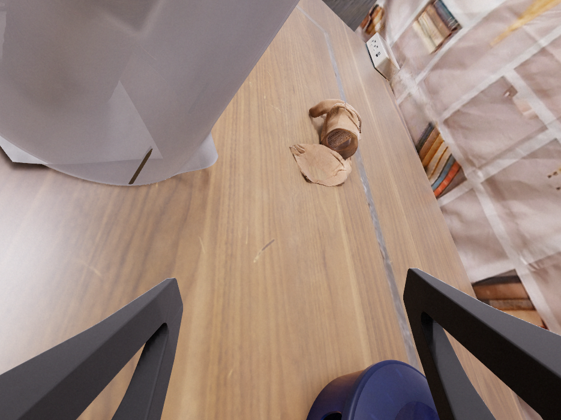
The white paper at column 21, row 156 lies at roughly 19.9 centimeters from the camera.
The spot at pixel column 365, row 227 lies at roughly 43.5 centimeters from the camera.
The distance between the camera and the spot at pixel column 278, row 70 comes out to 50.4 centimeters.
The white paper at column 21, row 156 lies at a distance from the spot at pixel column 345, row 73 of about 66.3 centimeters.
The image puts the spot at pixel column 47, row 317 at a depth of 17.2 centimeters.
